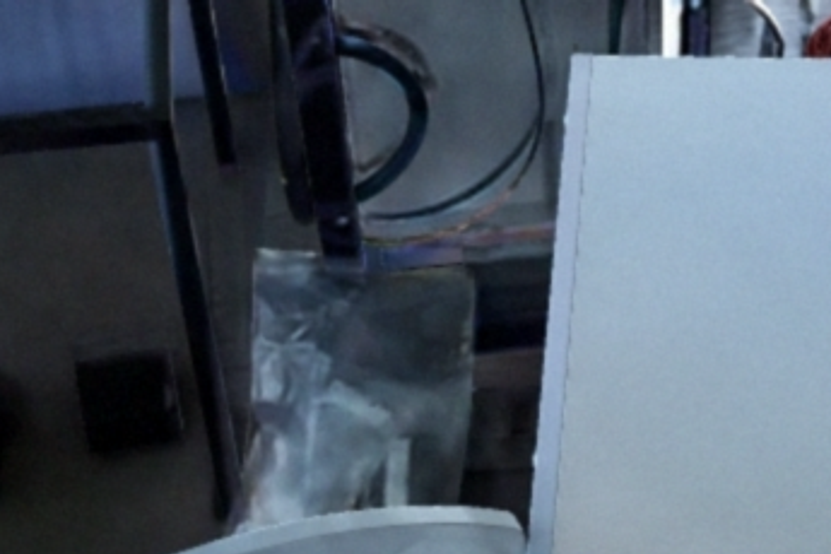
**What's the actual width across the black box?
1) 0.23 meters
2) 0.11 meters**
2)

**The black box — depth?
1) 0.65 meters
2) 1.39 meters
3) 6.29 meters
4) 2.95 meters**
4)

